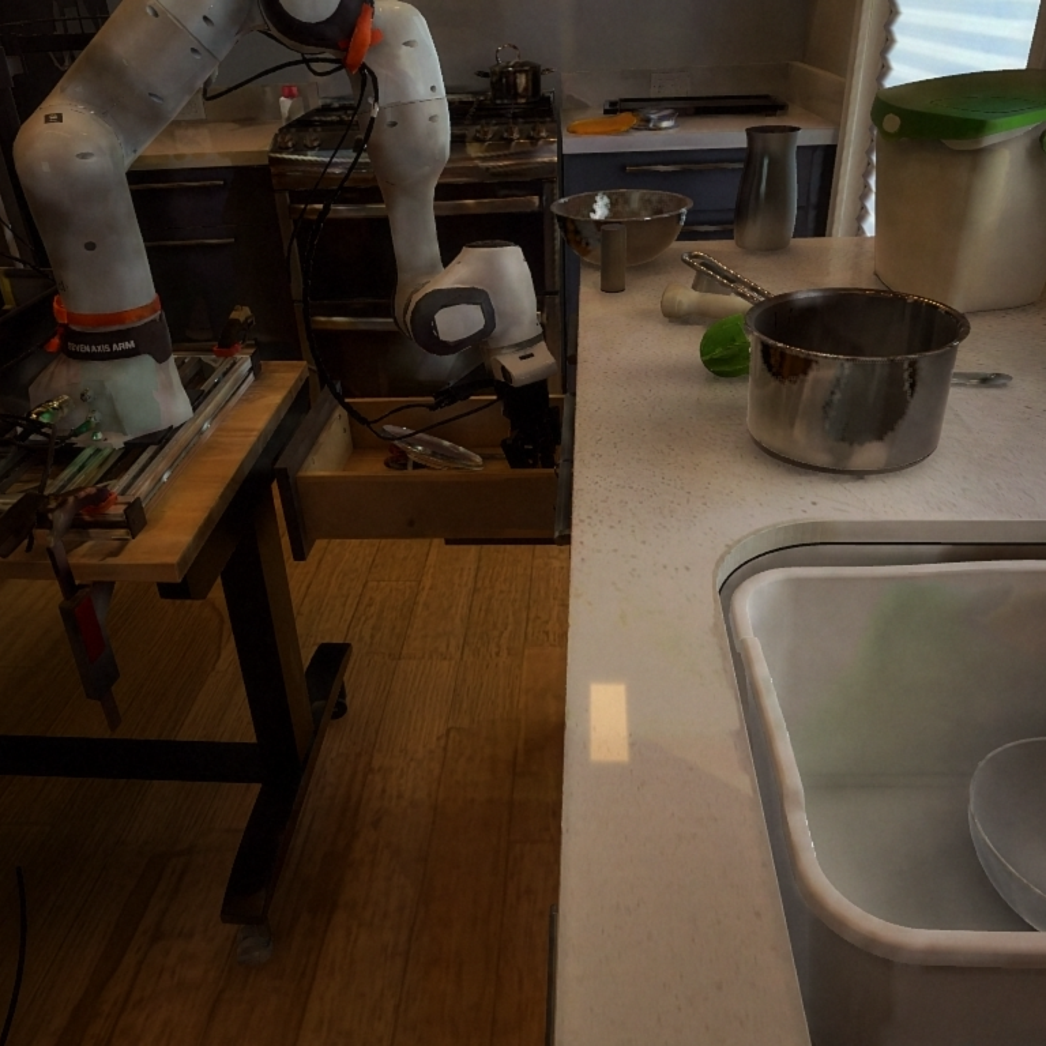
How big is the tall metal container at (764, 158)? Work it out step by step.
Actual size ≈ 17.6 cm
Edge pixels: (762, 251), (771, 125)
Apparent size = √((771 - 762)² + (251 - 125)²) = 126 px
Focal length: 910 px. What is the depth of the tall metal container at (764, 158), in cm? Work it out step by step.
Depth = focal length · actual size / apparent size = 910 · 17.6 / 126 = 127.1 cm
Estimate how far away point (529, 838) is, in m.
1.573
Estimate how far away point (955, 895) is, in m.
0.658
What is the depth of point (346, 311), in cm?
254.6
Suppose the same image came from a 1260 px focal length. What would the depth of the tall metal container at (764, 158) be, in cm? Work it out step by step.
Depth = focal length · actual size / apparent size = 1260 · 17.6 / 126 = 176.0 cm
